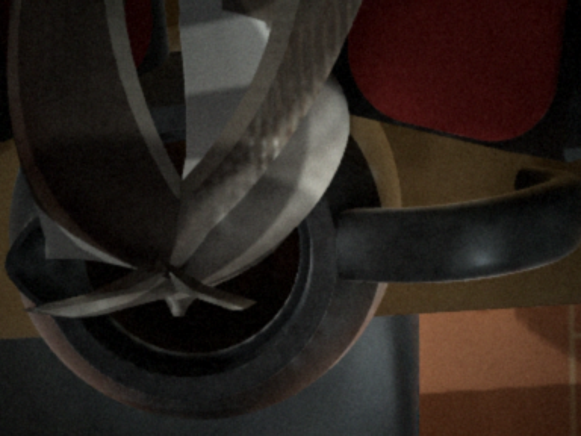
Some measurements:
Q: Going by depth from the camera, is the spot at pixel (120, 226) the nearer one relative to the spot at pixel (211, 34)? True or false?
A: true
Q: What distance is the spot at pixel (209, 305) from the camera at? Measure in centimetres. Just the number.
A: 37.9
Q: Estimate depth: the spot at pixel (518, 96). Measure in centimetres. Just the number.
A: 11.1
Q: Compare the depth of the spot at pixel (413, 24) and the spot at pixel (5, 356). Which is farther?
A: spot at pixel (5, 356)
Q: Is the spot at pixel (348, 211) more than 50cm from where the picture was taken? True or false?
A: false
